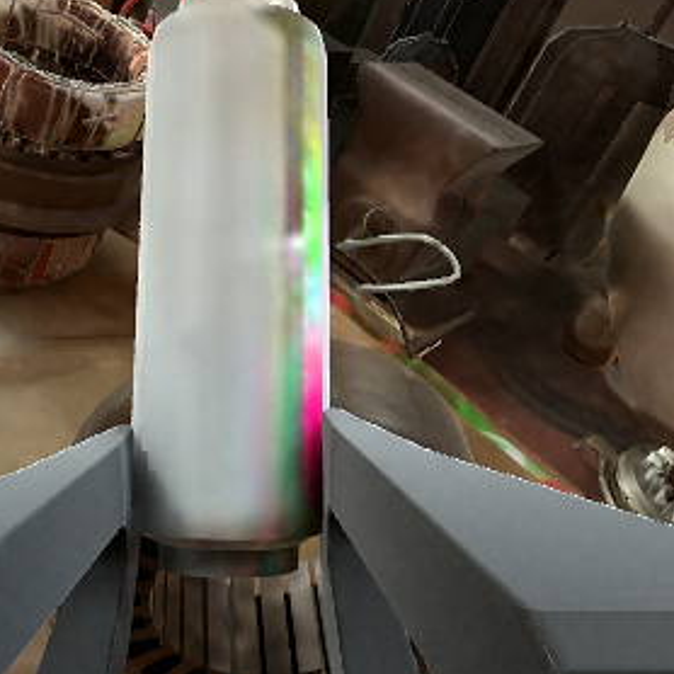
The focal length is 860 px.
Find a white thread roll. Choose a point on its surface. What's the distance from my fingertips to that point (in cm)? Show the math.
Where the fingertips would meet: pixel (229, 462), depth ≈ 11.5 cm
White thread roll: pixel (209, 149), depth ≈ 10.8 cm
Forward = object depth - fingertip depth = 10.8 - 11.5 = -0.7 cm
Right of the fingertips ≈ -0.2 cm
Down from the fingertips ≈ -4.1 cm
Straight-line distance = √(forward² + right² + down²) = √((-0.7)² + (-0.2)² + (-4.1)²) = 4.2 cm
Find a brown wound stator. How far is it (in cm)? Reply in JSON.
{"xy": [18, 115], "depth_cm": 27.2}
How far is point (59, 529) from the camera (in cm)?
7.2
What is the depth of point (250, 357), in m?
0.10
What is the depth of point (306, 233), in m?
0.11
